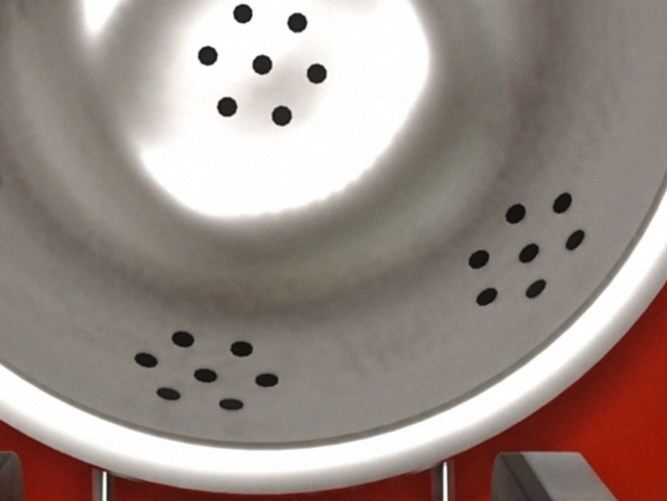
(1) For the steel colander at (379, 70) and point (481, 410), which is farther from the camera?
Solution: steel colander at (379, 70)
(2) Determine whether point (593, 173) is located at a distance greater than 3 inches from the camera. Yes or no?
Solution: Yes.
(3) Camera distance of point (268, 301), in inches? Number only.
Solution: 6.5
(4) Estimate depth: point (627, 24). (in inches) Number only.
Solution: 6.1
